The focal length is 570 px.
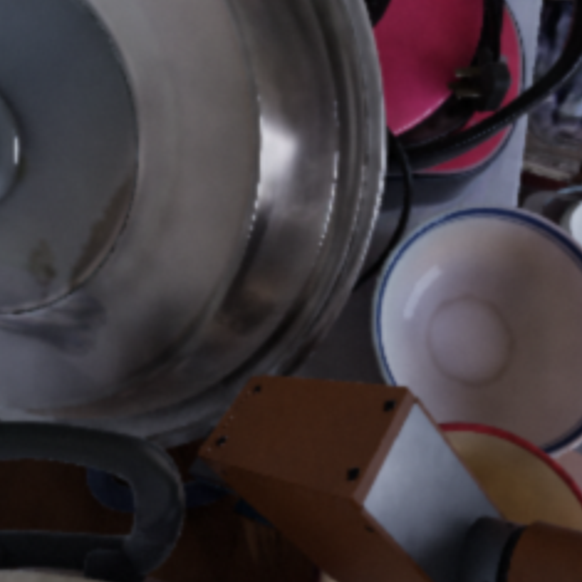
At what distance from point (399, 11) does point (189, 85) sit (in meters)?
0.26

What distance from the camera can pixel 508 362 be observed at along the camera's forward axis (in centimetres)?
48.2

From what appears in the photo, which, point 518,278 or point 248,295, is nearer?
point 248,295

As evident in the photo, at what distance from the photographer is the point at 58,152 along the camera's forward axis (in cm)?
24.5

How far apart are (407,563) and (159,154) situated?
0.603 ft

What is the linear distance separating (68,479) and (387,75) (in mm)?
362

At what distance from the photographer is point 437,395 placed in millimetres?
461

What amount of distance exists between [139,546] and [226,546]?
0.679ft

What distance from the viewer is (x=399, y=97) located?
414mm

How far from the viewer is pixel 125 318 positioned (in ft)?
0.86

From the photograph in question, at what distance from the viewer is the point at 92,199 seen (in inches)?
9.79

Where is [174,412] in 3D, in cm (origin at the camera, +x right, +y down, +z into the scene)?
(-6.7, 7.1, 32.6)

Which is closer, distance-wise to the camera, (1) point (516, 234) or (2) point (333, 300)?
(2) point (333, 300)

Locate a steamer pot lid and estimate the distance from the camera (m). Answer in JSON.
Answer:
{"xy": [110, 60], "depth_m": 0.237}

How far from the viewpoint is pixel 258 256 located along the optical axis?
10.09 inches

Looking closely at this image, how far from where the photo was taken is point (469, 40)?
1.430 feet

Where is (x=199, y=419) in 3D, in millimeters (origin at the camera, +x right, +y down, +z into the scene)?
(-53, 76, 331)
